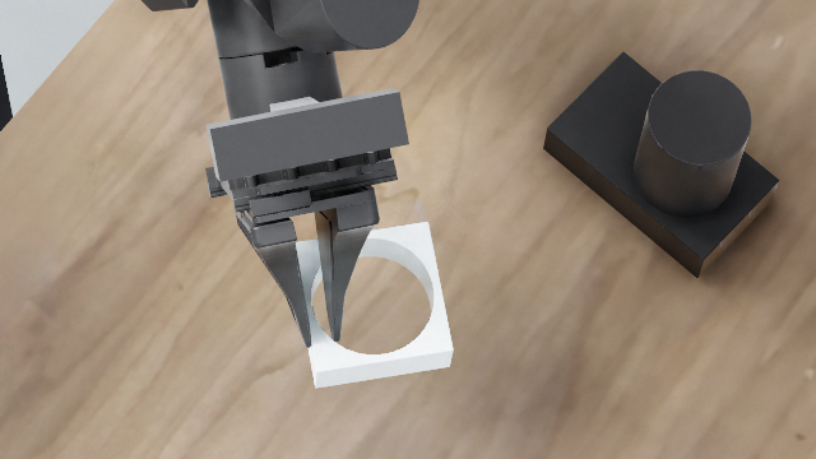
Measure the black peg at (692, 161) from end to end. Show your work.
Actual size ~ 11.9 cm
Edges: (595, 80), (757, 216)
Size in pixels = sqrt((757 - 595)**2 + (216 - 80)**2) = 212 px
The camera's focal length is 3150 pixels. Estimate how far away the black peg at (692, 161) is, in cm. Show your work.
Distance = focal length * actual size / size in pixels = 3150 * 11.9 / 212 = 176.8 cm
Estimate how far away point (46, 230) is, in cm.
175.8
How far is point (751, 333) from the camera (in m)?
1.750
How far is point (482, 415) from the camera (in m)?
1.726
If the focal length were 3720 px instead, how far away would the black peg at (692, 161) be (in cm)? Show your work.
Distance = focal length * actual size / size in pixels = 3720 * 11.9 / 212 = 208.8 cm
